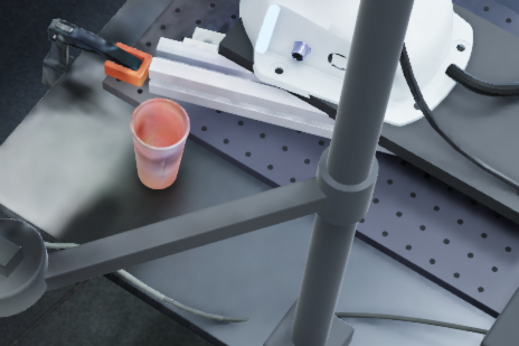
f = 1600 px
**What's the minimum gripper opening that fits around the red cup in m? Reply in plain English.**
The physical width of the red cup comes out to 0.05 meters.

